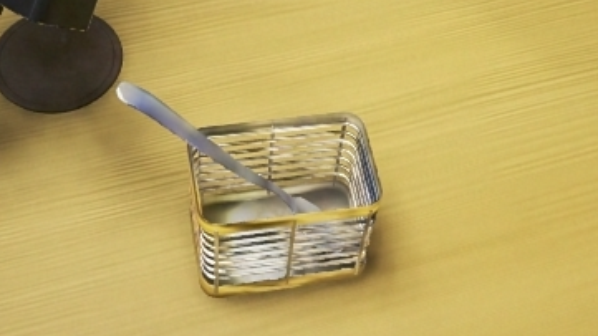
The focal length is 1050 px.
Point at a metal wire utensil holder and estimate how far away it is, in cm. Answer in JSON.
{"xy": [229, 239], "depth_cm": 63.7}
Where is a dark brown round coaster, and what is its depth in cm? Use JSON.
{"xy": [86, 63], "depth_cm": 80.4}
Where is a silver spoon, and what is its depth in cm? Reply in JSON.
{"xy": [191, 136], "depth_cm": 64.6}
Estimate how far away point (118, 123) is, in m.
0.778
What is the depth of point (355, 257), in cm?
69.7
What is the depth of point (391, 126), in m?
0.791
